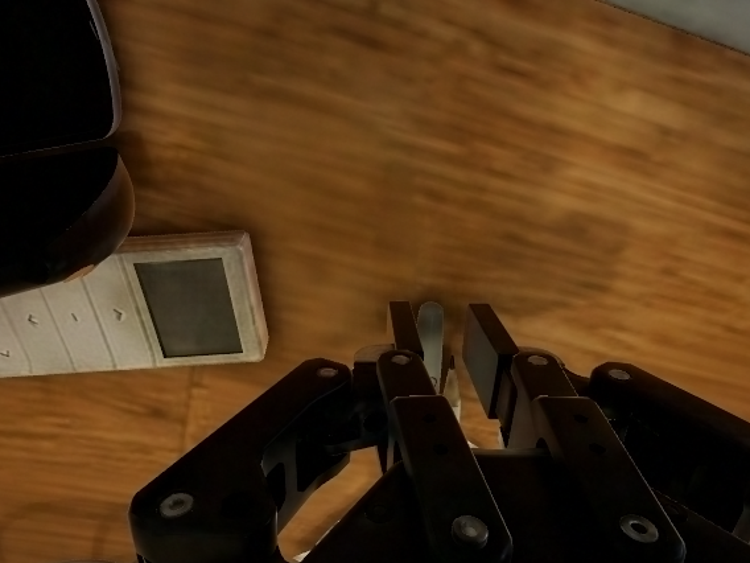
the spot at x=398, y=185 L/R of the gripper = left
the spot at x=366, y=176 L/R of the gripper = left
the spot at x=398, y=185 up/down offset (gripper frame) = up: 0.047 m
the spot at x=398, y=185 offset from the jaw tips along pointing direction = 0.007 m
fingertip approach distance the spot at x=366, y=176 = 0.006 m
